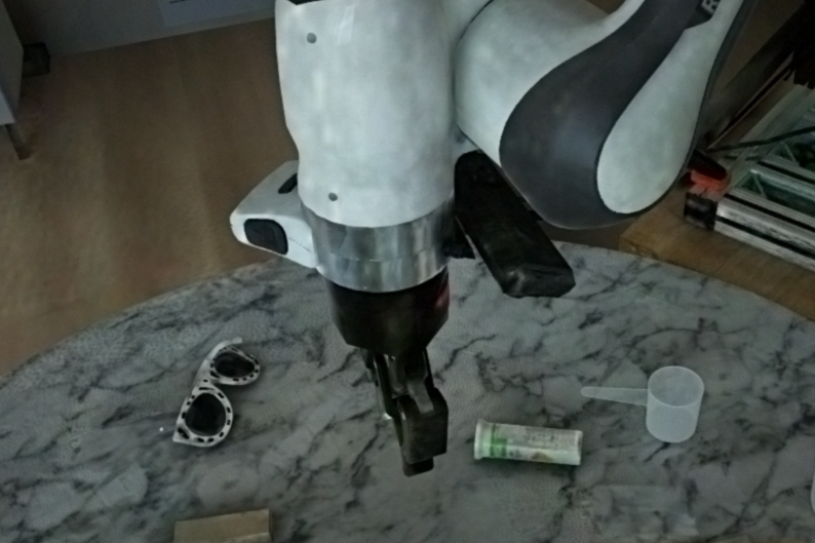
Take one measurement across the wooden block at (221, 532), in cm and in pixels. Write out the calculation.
True size ≈ 7.6 cm
Opposite edges: (173, 540), (272, 525)
Size in pixels = √((272 − 173)² + (540 − 525)²) = 100 px
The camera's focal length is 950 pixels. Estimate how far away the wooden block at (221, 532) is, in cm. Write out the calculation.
Distance = focal length × true size ÷ size in pixels = 950 × 7.6 ÷ 100 = 72.2 cm
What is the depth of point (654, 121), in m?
0.445
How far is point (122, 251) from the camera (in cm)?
221.7
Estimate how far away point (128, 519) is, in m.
0.779
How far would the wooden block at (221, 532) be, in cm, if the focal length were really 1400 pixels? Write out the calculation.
Distance = focal length × true size ÷ size in pixels = 1400 × 7.6 ÷ 100 = 106.4 cm
